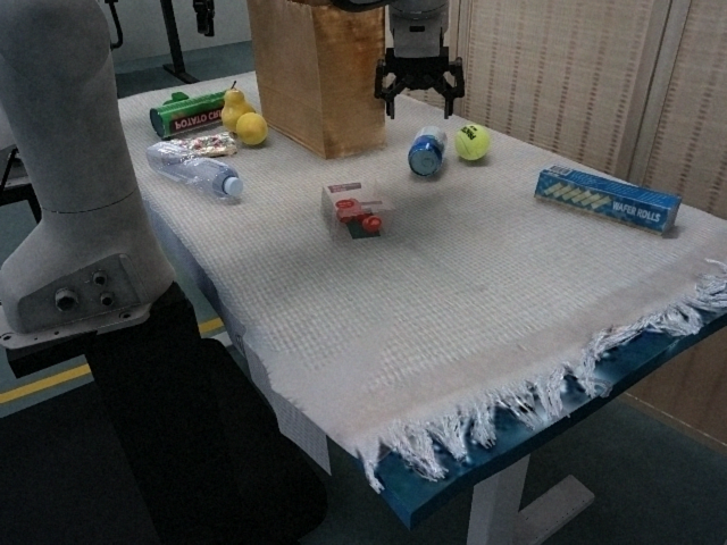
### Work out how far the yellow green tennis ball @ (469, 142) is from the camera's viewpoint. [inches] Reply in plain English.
Maybe 42.2in.

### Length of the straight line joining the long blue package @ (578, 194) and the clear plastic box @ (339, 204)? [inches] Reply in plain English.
I'd say 15.3in.

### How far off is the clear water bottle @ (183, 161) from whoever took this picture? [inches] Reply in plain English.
Roughly 39.9in from the viewpoint.

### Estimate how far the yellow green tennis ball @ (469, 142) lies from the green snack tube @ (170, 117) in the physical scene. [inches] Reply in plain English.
About 25.2in, straight-line.

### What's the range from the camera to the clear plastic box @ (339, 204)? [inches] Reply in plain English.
It's about 34.0in away.

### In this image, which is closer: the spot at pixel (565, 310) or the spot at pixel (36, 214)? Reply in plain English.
The spot at pixel (565, 310) is closest.

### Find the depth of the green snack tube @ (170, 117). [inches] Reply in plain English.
48.5in.

